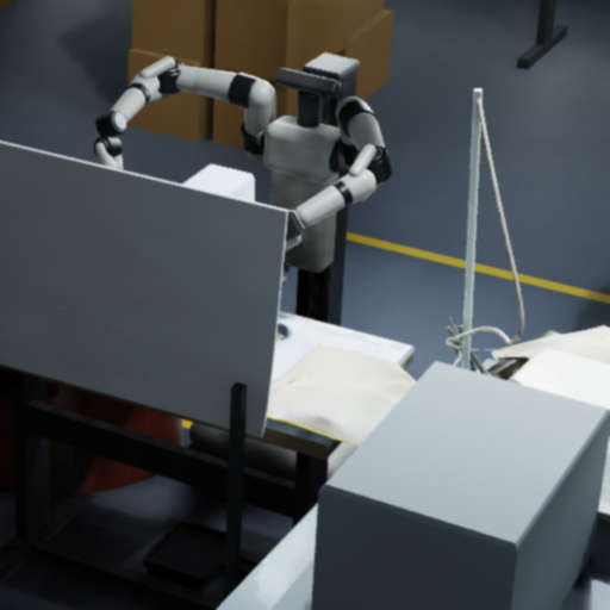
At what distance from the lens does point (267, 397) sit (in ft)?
13.62

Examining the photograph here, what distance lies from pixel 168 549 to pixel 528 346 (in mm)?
1104

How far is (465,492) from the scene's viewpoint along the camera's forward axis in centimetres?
334.4

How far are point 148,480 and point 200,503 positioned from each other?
188mm

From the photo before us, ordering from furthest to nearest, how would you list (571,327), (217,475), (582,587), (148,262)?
(571,327)
(217,475)
(148,262)
(582,587)

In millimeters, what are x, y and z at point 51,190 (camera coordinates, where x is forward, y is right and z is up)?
(4149, -570, 259)

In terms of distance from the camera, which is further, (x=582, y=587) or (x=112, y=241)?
(x=112, y=241)

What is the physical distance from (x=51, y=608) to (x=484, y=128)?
1.73 metres

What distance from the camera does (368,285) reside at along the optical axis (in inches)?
254.36

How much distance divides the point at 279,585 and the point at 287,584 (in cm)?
1.7

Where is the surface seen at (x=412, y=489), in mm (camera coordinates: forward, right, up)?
(3346, 196, -334)

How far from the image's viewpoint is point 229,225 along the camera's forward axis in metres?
3.98

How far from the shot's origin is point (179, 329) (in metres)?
4.17

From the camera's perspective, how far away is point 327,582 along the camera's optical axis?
342.8 centimetres

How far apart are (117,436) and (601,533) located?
4.450 feet

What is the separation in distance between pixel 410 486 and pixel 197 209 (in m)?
0.94

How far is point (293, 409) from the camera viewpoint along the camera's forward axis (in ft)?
13.81

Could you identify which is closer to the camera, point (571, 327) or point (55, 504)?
point (55, 504)

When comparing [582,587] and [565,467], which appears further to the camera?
[582,587]

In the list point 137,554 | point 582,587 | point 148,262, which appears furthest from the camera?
point 137,554

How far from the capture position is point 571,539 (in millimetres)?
3580

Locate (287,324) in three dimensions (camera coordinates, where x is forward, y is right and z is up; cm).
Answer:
(464.5, -4.4, -5.0)

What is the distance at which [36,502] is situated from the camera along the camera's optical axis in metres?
4.94
